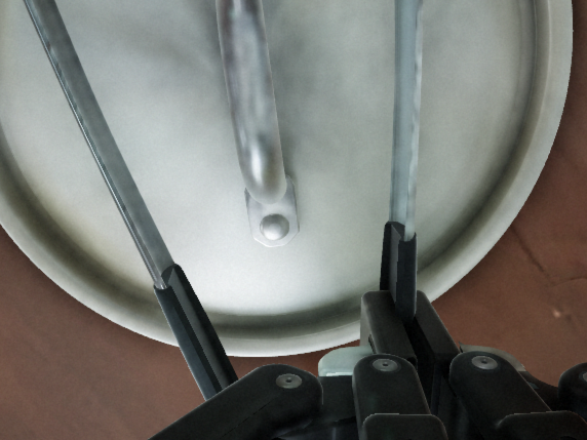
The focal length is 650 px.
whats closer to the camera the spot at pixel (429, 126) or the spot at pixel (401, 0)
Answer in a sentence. The spot at pixel (401, 0) is the nearer one.
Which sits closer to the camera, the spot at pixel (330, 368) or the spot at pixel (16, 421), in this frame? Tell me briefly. Going with the spot at pixel (330, 368).
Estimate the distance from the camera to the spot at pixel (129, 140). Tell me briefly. 20 centimeters.
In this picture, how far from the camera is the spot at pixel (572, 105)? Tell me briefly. Roughly 21 centimeters.
